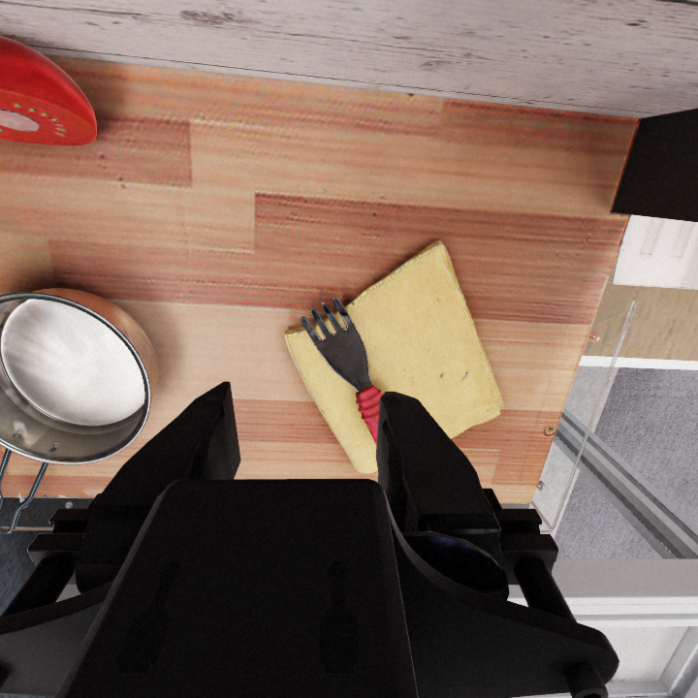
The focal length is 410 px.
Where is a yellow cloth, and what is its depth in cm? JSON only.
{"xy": [409, 302], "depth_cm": 22.9}
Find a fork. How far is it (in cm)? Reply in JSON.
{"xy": [349, 367], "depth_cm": 24.0}
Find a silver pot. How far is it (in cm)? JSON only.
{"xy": [24, 394], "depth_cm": 24.4}
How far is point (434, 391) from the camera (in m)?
0.25
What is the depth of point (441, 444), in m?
0.09
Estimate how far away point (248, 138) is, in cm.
20.0
